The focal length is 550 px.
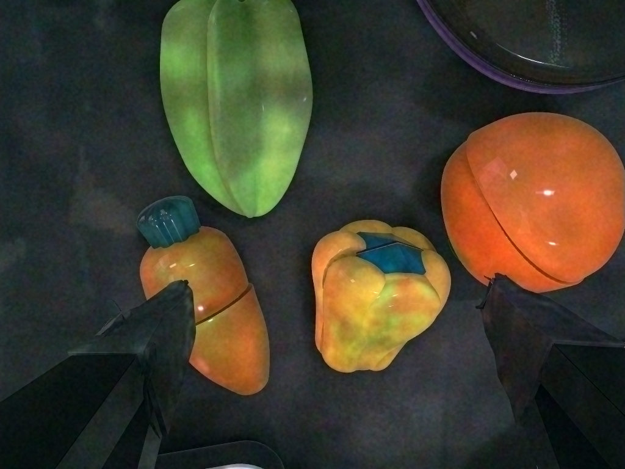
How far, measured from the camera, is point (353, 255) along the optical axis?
191mm

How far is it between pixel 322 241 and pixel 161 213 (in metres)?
0.057

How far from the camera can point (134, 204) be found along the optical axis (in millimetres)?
221

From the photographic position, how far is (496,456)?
0.258 metres

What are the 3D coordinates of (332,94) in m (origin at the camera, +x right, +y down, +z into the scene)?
(0.008, -0.052, 0.208)

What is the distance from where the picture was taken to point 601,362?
8.7cm

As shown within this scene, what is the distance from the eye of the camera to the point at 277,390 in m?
0.248

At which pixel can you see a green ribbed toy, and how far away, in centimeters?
(251, 88), 17.2 centimeters

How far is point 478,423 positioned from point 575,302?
7.0 cm

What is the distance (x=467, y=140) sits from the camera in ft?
0.595

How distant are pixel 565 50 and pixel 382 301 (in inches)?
3.64

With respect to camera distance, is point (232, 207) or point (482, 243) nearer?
point (482, 243)

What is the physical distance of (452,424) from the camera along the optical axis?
9.95 inches

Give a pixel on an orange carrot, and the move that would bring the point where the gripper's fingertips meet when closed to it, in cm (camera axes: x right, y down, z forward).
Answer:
(209,276), offset (-4.1, 0.4, 7.6)

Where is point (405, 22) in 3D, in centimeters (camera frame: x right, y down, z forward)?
(3.4, -7.6, 20.0)

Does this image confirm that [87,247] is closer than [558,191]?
No

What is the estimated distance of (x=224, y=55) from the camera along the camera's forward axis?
159 mm

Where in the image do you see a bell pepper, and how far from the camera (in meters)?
[356, 279], 0.180 meters

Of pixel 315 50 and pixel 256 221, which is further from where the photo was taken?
pixel 256 221

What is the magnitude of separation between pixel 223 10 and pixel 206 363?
122 millimetres
